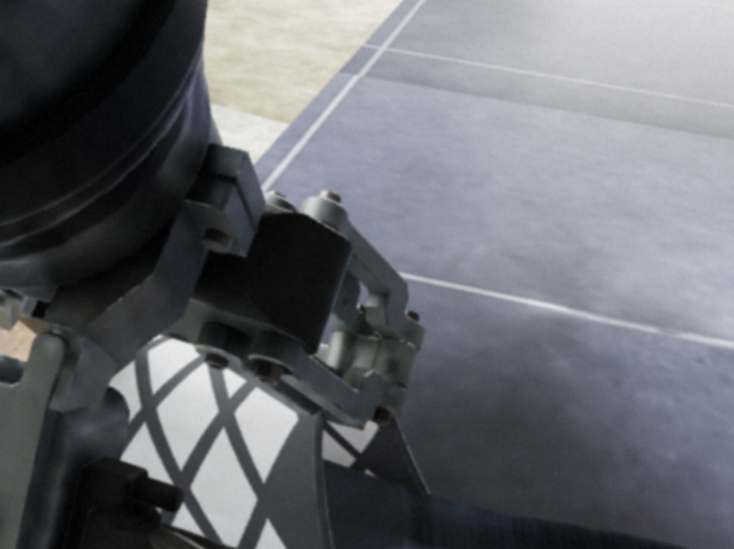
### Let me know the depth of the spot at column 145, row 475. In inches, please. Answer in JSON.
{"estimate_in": 6.0}

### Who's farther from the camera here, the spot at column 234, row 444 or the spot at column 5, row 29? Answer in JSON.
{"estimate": "spot at column 234, row 444"}

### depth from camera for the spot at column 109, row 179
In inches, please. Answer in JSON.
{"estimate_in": 4.6}

